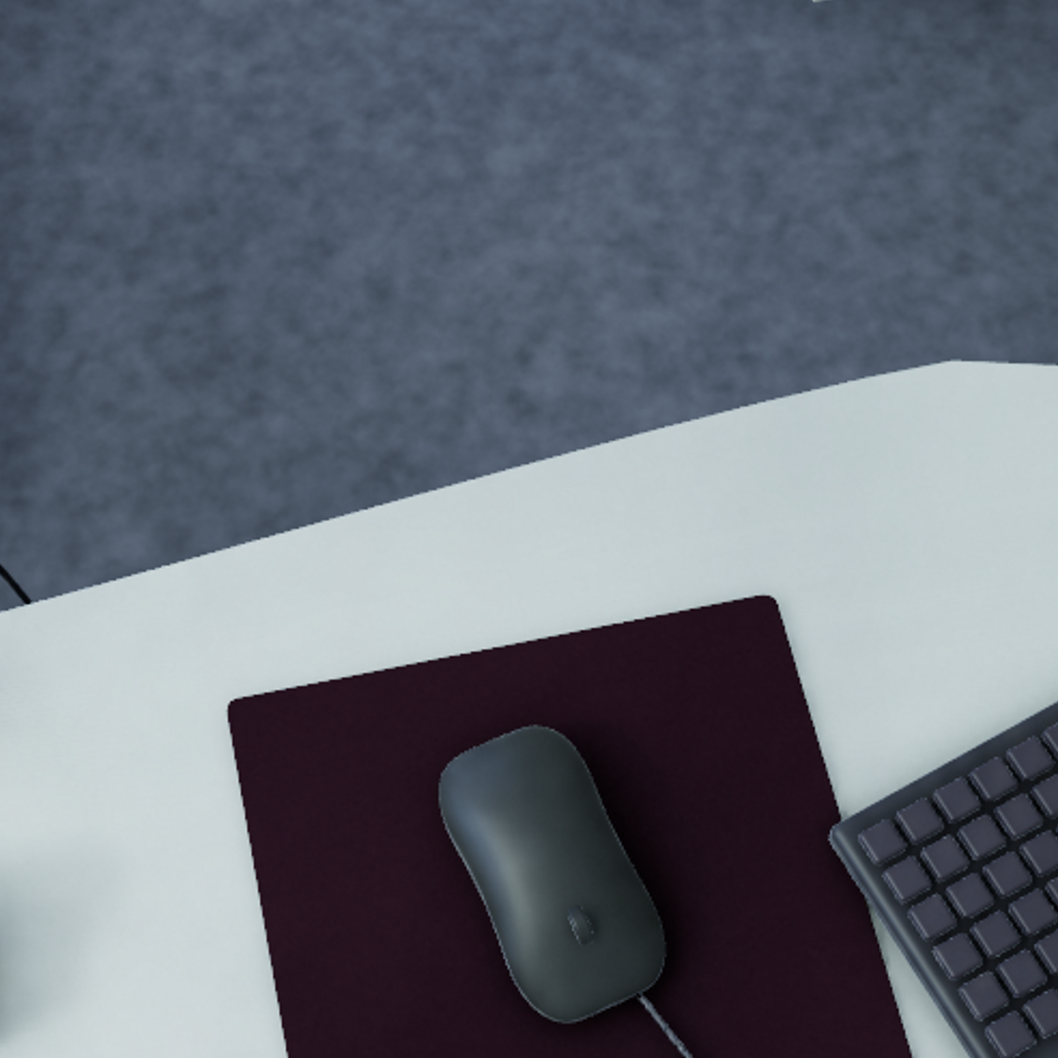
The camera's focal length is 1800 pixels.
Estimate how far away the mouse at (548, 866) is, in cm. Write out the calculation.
Physical size: about 12.7 cm
Edge pixels: (491, 739), (612, 1006)
Apparent size = sqrt((612 - 491)^2 + (1006 - 739)^2) = 293 px
Distance = focal length * physical size / apparent size = 1800 * 12.7 / 293 = 78.0 cm
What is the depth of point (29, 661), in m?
0.84
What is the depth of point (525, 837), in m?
0.76
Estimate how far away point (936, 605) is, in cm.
83.8
